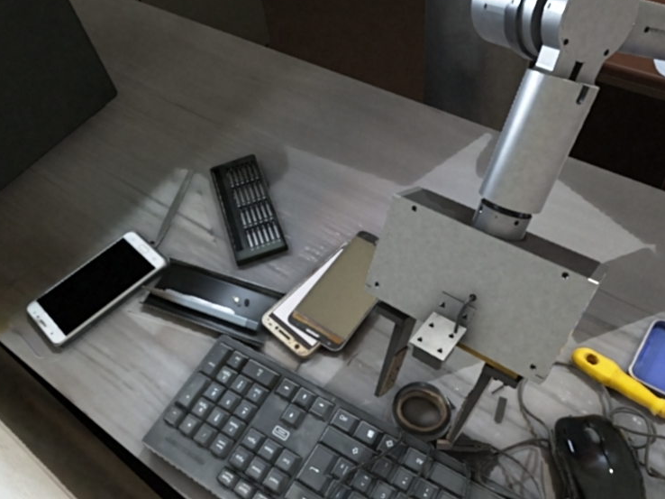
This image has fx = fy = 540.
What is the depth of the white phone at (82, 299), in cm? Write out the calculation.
Physical span ≈ 15.3 cm
Edge pixels: (42, 330), (153, 245)
Span in pixels = √((153 - 42)² + (330 - 245)²) = 140 px
Distance = focal length · physical span / span in pixels = 540 · 15.3 / 140 = 59.0 cm
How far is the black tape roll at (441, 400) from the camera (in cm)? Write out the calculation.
Physical span ≈ 5.4 cm
Edge pixels: (394, 395), (449, 425)
Span in pixels = √((449 - 394)² + (425 - 395)²) = 63 px
Distance = focal length · physical span / span in pixels = 540 · 5.4 / 63 = 46.3 cm
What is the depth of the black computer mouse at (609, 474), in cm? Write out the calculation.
Physical span ≈ 5.3 cm
Edge pixels: (572, 488), (639, 465)
Span in pixels = √((639 - 572)² + (488 - 465)²) = 71 px
Distance = focal length · physical span / span in pixels = 540 · 5.3 / 71 = 40.3 cm
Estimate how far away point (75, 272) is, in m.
0.64
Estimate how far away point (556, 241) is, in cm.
57.1
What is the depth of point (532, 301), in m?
0.36
